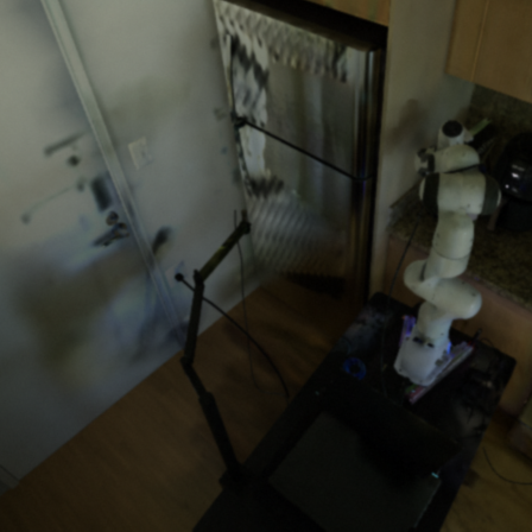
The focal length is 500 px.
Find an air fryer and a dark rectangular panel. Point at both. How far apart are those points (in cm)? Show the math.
Air fryer: pixel (531, 188), depth: about 200.4 cm
Dark rectangular panel: pixel (375, 467), depth: about 146.7 cm
Gap in the image plane: about 109.7 cm
Depth gap = 200.4 - 146.7 = 53.7 cm
Distance = sqrt(gap in the image plane^2 + depth gap^2) = sqrt(109.7^2 + 53.7^2) = 122.1 cm
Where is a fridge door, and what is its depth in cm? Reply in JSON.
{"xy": [324, 249], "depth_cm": 232.6}
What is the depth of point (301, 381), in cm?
268.5
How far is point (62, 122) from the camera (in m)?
1.70
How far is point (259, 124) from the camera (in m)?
2.11
